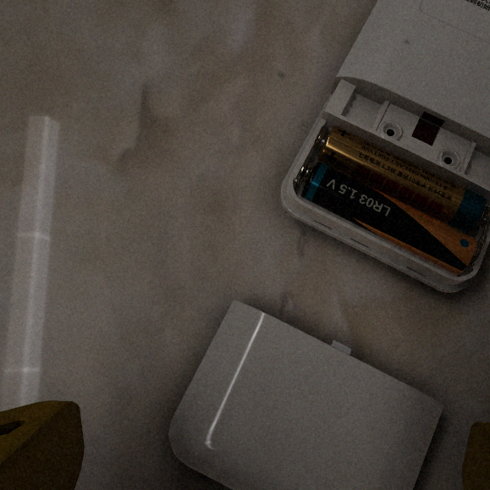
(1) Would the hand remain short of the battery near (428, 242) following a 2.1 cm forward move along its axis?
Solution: yes
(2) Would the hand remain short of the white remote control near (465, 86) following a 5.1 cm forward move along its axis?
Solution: yes
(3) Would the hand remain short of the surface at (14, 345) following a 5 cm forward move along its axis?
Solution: no
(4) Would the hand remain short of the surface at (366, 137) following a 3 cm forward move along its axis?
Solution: yes
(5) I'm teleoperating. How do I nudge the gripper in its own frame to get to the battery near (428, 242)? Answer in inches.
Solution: You'd move 1.4 in right, 0.6 in up and 1.7 in forward.
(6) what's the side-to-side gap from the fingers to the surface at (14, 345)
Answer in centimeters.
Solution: Looks like 6.3 cm left.
